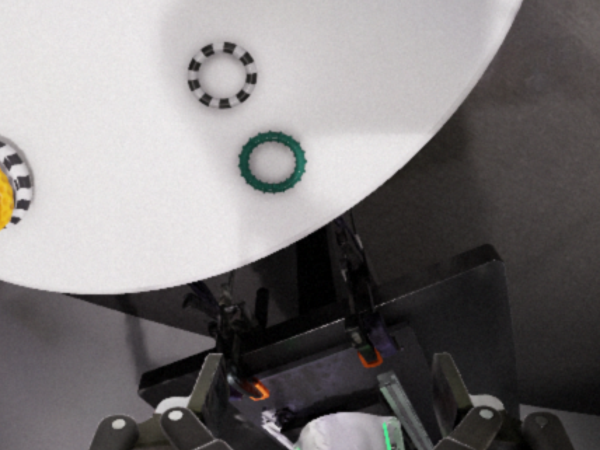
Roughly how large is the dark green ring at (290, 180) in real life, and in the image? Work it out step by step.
True size: about 6.2 cm
Edge pixels: (238, 157), (305, 166)
Size in the image = sqrt((305 - 238)^2 + (166 - 157)^2) = 68 px
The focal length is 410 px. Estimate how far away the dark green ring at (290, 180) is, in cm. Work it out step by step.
Distance from the camera = focal length * true size / size in the image = 410 * 6.2 / 68 = 37.4 cm
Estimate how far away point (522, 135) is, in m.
1.45
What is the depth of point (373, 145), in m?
0.37
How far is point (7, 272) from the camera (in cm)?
42.6
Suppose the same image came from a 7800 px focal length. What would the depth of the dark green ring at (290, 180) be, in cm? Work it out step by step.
Distance from the camera = focal length * true size / size in the image = 7800 * 6.2 / 68 = 711.2 cm
